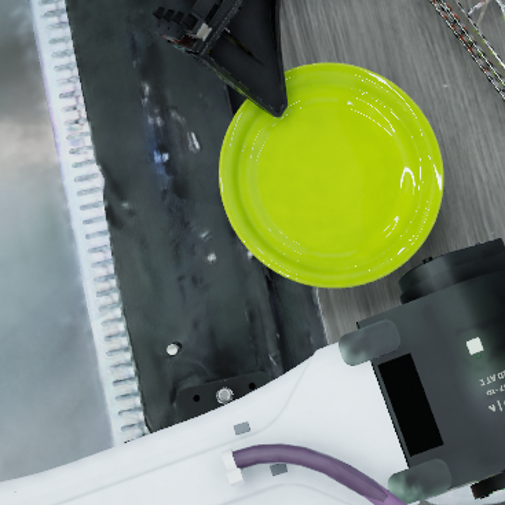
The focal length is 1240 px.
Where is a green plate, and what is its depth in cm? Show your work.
Pixel: (315, 219)
Edges: (242, 241), (422, 111)
Size in the image = √((422 − 242)² + (241 − 111)²) = 222 px
Actual size ≈ 15.1 cm
Depth = focal length × actual size ÷ size in the image = 1240 × 15.1 ÷ 222 = 84.3 cm
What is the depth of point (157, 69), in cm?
92.4
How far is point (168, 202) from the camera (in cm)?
90.5
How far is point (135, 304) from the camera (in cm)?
89.1
